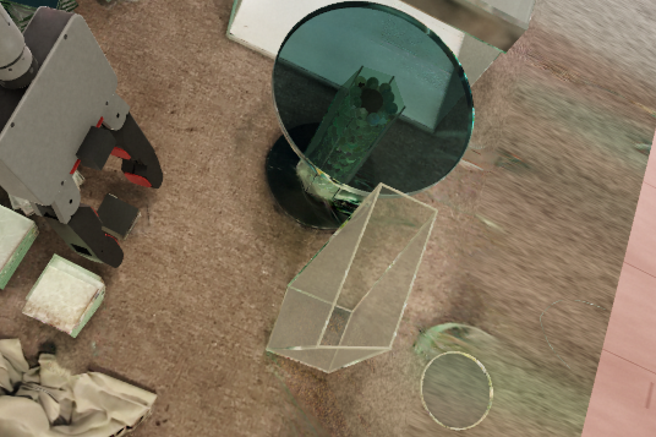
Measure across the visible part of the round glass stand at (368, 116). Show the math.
Real size ≈ 25.5 cm
Edge pixels: (274, 111), (473, 122)
Size in the image = sqrt((473 - 274)^2 + (122 - 111)^2) = 199 px
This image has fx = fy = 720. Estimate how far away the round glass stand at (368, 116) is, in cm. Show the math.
Distance = focal length * real size / size in the image = 720 * 25.5 / 199 = 92.3 cm
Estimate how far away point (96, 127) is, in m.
0.805
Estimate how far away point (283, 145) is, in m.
1.112
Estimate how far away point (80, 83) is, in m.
0.767
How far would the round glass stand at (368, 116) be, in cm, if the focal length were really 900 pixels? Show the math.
Distance = focal length * real size / size in the image = 900 * 25.5 / 199 = 115.3 cm
